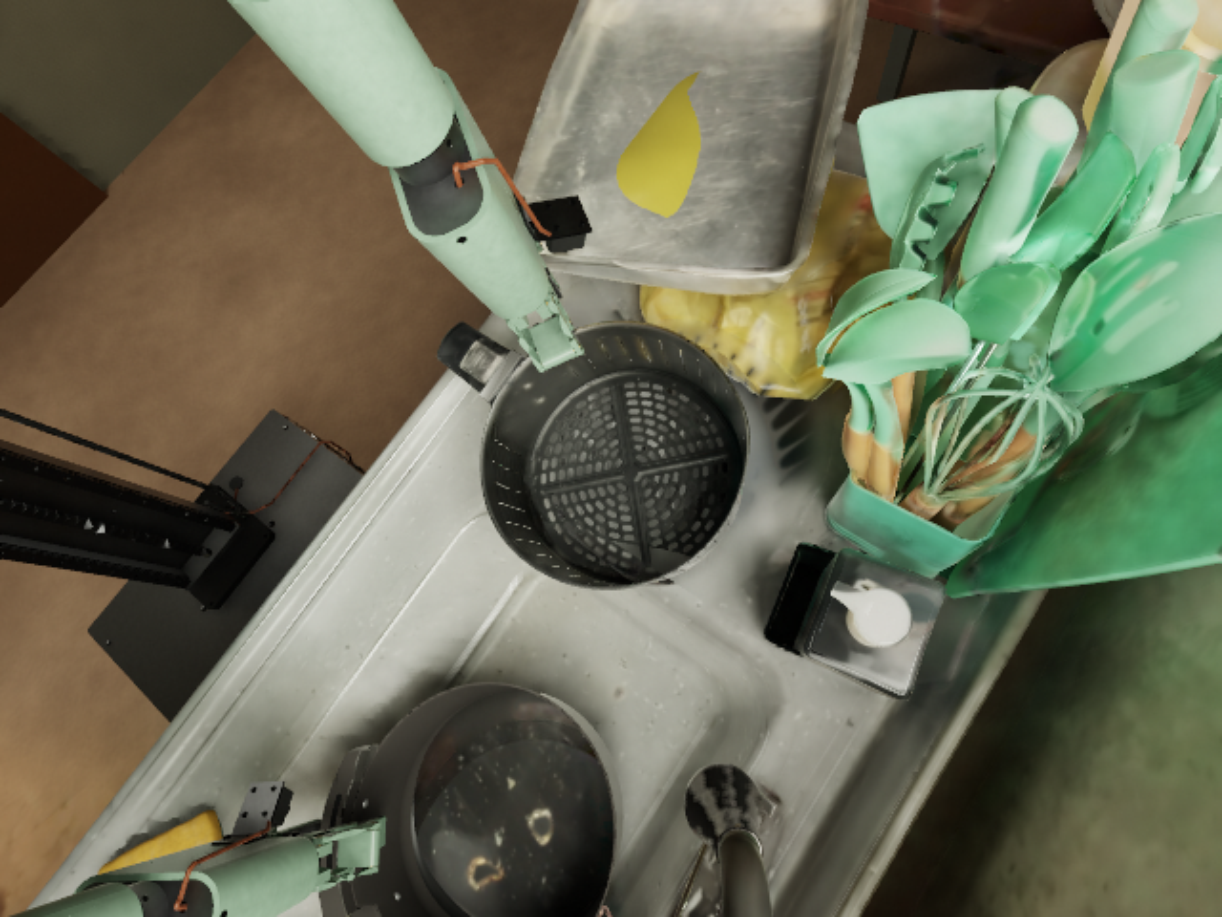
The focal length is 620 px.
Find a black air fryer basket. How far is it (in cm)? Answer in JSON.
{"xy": [489, 369], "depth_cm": 51.6}
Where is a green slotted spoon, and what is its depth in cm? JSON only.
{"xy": [1119, 323], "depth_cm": 28.0}
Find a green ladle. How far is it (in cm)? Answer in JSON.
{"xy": [869, 348], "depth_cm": 27.3}
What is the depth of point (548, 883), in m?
0.573
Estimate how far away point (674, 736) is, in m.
0.609
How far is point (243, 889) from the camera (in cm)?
36.0
